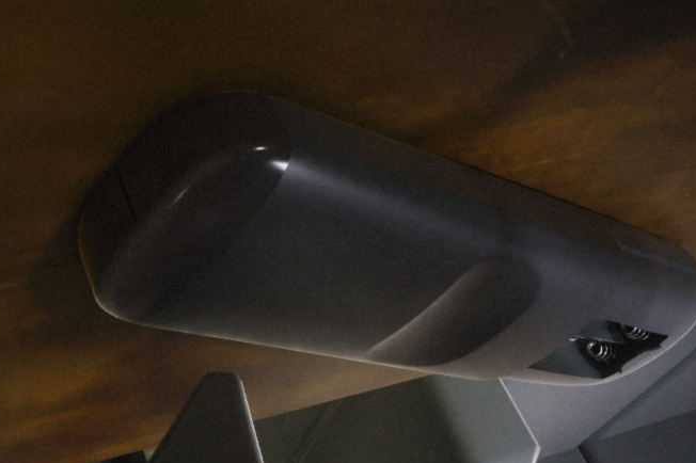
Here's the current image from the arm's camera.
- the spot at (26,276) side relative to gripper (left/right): Left
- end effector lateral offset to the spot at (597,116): Right 7.1 centimeters
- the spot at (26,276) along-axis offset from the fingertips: 3.4 centimeters
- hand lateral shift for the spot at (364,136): Right 2.1 centimeters
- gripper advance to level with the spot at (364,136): 4.5 centimeters
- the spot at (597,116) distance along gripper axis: 7.7 centimeters
